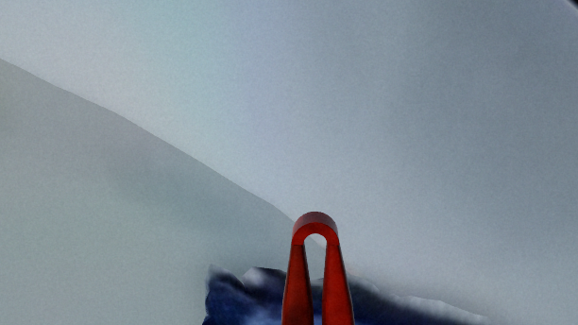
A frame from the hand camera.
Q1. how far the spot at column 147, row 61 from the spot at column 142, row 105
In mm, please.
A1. ~17 millimetres

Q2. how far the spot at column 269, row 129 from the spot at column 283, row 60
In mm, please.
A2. ~28 millimetres

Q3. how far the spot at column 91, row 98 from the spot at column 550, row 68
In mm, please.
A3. ~179 millimetres

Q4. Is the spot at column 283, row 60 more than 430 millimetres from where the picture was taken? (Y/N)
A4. N

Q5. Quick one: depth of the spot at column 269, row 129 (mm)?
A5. About 305 millimetres.

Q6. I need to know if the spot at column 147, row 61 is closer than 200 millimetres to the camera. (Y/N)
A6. N

